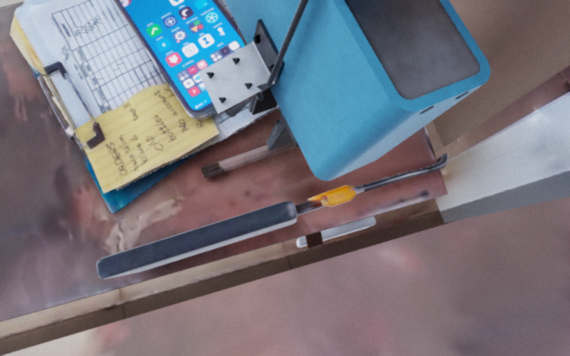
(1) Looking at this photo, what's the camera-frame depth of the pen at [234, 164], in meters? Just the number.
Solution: 0.295
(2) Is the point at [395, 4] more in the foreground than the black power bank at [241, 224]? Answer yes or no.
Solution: Yes
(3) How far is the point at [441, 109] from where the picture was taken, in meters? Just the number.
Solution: 0.133
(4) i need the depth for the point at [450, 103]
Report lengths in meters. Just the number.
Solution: 0.130
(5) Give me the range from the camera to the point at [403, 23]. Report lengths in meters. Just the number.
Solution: 0.123
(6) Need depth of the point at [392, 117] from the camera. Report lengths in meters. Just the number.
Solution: 0.118
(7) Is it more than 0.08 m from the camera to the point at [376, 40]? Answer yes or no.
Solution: Yes
